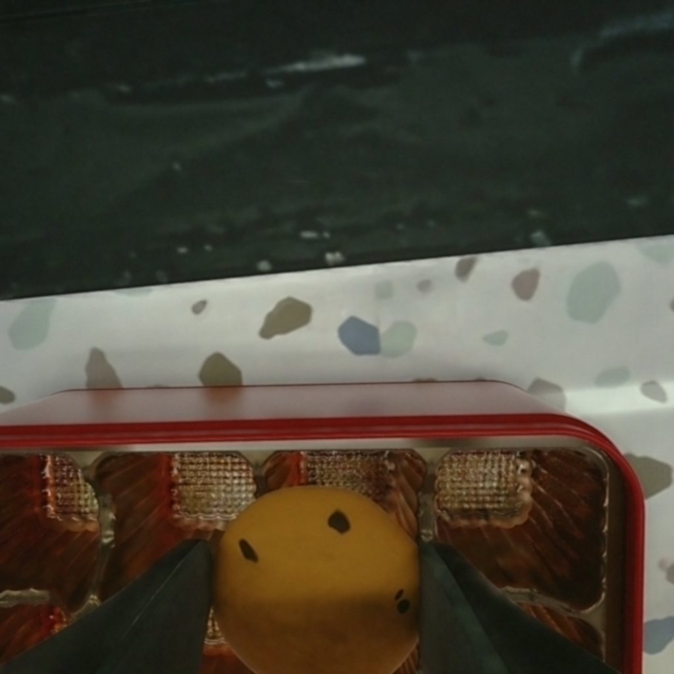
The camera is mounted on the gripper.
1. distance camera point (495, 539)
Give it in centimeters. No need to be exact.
16
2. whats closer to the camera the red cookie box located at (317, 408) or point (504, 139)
red cookie box located at (317, 408)
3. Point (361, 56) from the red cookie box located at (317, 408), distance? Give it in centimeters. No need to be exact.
11
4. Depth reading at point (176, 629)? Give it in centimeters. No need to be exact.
8
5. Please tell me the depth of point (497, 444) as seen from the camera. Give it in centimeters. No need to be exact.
13
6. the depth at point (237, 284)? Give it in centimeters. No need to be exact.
18
